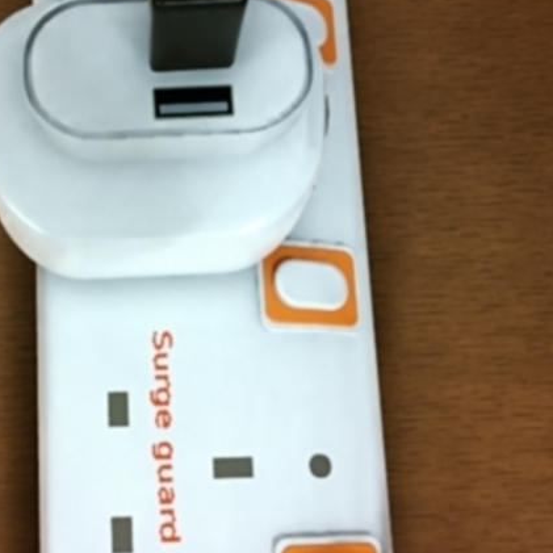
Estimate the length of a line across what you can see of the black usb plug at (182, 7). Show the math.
Physical size ≈ 1.4 cm
Opposite edges: (148, 7), (246, 7)
Size in pixels = 246 - 148 = 98 px
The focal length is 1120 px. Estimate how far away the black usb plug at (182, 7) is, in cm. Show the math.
Depth = focal length × physical size / size in pixels = 1120 × 1.4 / 98 = 16.0 cm
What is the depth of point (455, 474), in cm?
22.6
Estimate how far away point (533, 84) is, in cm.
24.6
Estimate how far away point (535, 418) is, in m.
0.229
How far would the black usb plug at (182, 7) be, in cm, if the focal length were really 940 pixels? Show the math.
Depth = focal length × physical size / size in pixels = 940 × 1.4 / 98 = 13.4 cm
